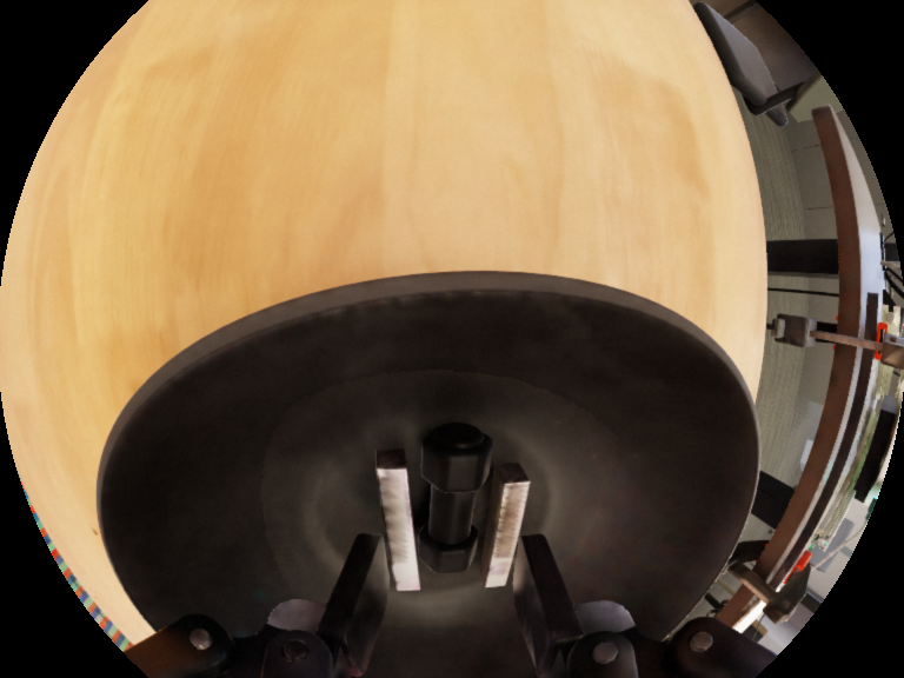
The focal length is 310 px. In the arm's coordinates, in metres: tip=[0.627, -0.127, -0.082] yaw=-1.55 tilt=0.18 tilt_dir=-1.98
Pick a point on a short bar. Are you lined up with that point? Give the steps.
Short bar: pixel (399, 552)
Going straight down, the gripper lands at: (445, 537)
Offset right in the image ≈ -0.015 m
Offset up in the image ≈ -0.008 m
Image right, in the arm's axes = (cos(yaw), sin(yaw)) = (cos(-1.55), sin(-1.55)) = (0.021, -1.000)
Image up, in the arm's axes = (-sin(yaw), cos(yaw)) = (1.000, 0.021)
Move = offset right × image right + offset up × image up = -0.015 × (0.021, -1.000) + (-0.008) × (1.000, 0.021) = (-0.008, 0.015) m
Goal = tip + move = (0.627, -0.127) + (-0.008, 0.015) = (0.619, -0.112) m
Length of the move = √((-0.008)² + 0.015²) = 0.017 m
Lined up (within 0.02 m)? 0.017 < 0.02, so yes
